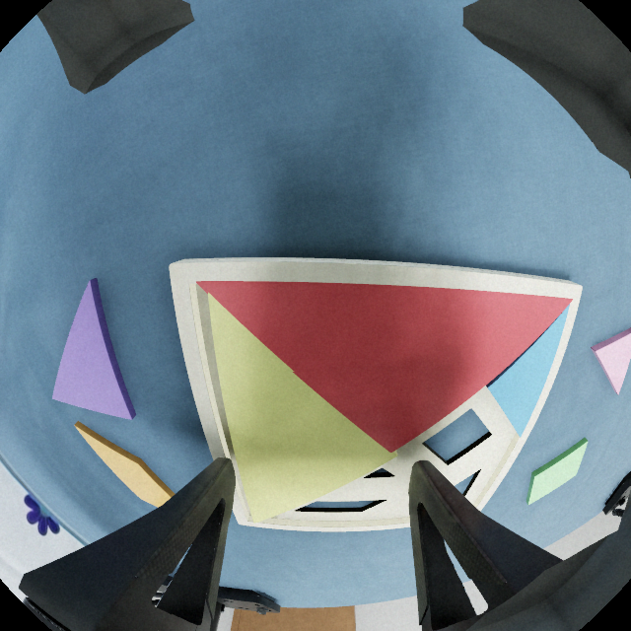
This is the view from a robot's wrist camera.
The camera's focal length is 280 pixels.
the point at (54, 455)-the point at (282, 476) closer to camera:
The point at (282, 476)
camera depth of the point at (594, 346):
82 mm
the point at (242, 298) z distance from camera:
72 mm
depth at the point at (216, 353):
78 mm
